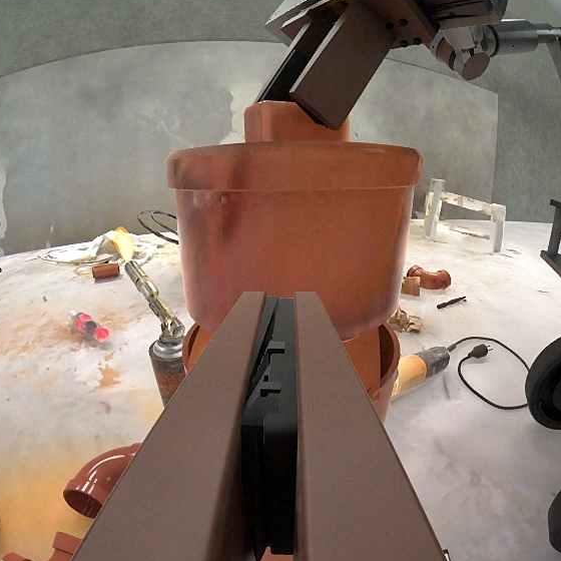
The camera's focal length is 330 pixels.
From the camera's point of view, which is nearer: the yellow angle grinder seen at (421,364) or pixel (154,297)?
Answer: Pixel (154,297).
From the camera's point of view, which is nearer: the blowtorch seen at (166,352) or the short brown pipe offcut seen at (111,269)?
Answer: The blowtorch.
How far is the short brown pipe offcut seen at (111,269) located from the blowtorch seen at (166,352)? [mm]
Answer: Approx. 857 mm.
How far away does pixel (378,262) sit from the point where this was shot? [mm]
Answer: Approx. 115 mm.
